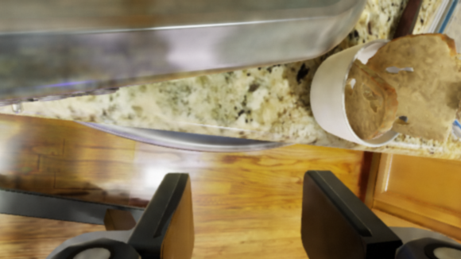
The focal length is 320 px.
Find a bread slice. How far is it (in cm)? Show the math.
Location: (430, 103)
Edge pixels: (410, 35), (448, 137)
Size in the image = sqrt((448 - 410)^2 + (137 - 35)^2) = 109 px
Physical size: about 10.1 cm
Distance = focal length * physical size / size in the image = 320 * 10.1 / 109 = 29.7 cm
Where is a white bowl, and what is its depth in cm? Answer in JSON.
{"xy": [327, 115], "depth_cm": 31.9}
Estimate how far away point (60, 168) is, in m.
1.069
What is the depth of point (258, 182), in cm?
144.2
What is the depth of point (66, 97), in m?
0.159
